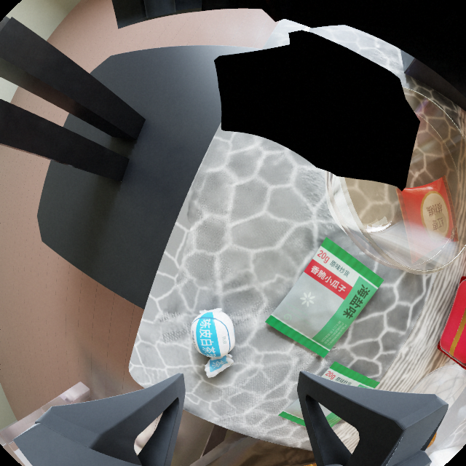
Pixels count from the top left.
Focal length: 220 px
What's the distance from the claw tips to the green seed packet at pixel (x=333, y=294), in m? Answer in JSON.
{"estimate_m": 0.099}
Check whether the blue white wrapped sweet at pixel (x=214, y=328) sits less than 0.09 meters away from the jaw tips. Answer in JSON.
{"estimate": true}
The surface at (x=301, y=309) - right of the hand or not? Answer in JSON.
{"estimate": true}
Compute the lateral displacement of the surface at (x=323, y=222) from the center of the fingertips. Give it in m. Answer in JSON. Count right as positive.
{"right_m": 0.066}
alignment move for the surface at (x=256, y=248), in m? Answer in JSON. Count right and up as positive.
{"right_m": 0.014, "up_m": 0.069}
